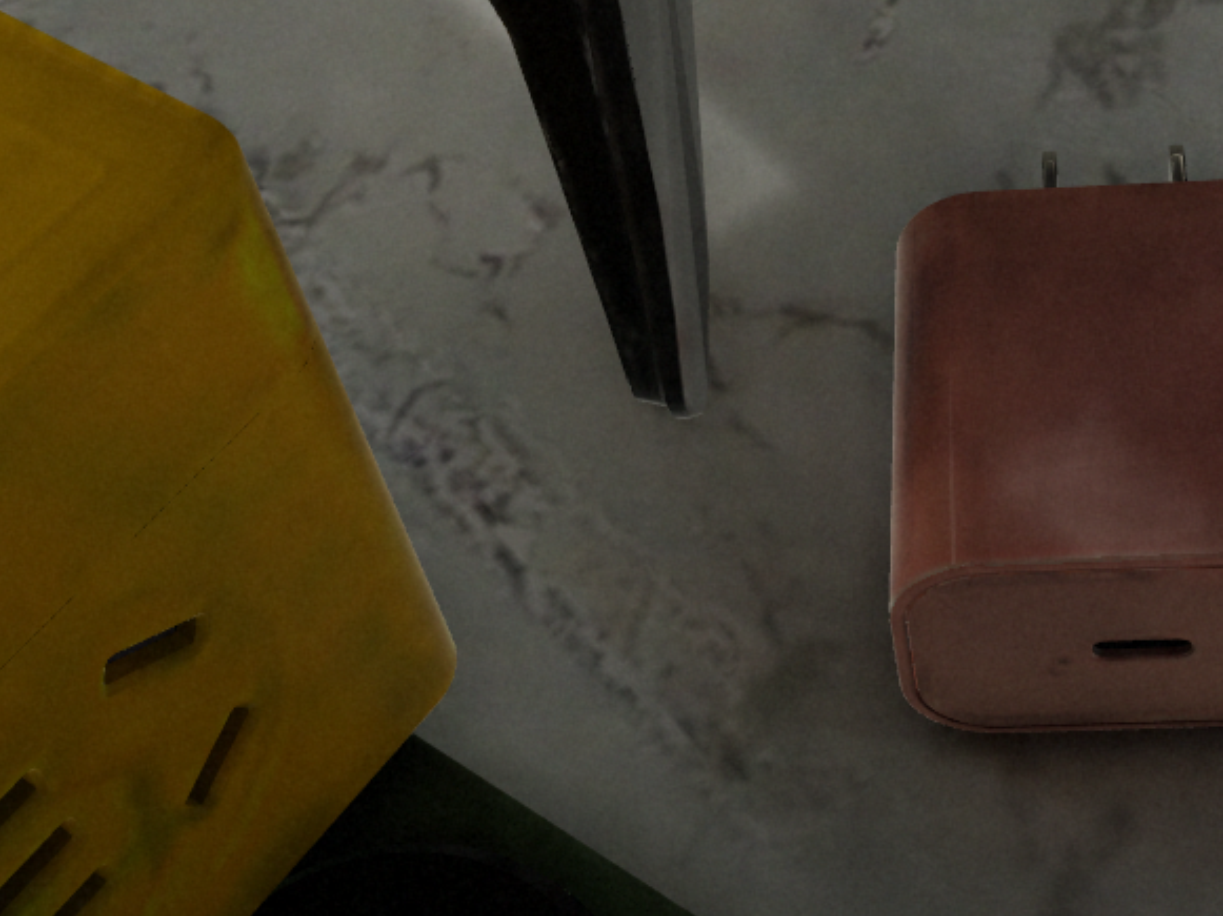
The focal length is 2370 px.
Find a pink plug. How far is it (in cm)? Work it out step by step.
Position in the image: (1091, 428)
Opposite edges: (1130, 183), (1146, 728)
Span in pixels = √((1146 - 1130)² + (728 - 183)²) = 545 px
True span ≈ 4.9 cm
Depth = focal length × true span / span in pixels = 2370 × 4.9 / 545 = 21.3 cm
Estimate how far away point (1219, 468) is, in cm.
19.7
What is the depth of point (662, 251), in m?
0.20
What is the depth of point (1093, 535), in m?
0.19
